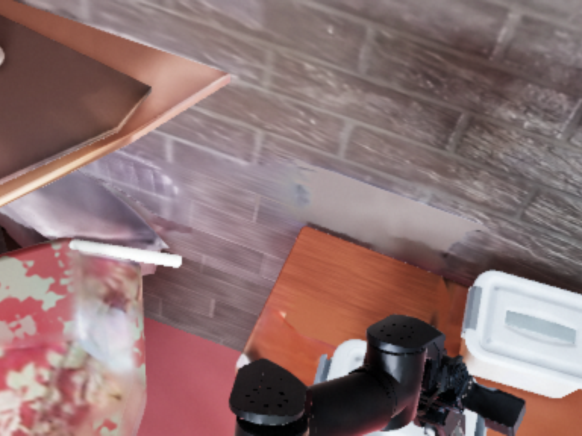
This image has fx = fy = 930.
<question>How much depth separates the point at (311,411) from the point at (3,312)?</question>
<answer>73 cm.</answer>
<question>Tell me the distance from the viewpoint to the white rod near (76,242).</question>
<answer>187 cm.</answer>
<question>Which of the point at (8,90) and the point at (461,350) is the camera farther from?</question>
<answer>The point at (461,350).</answer>
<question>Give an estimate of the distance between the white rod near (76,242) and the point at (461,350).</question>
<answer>78 cm.</answer>
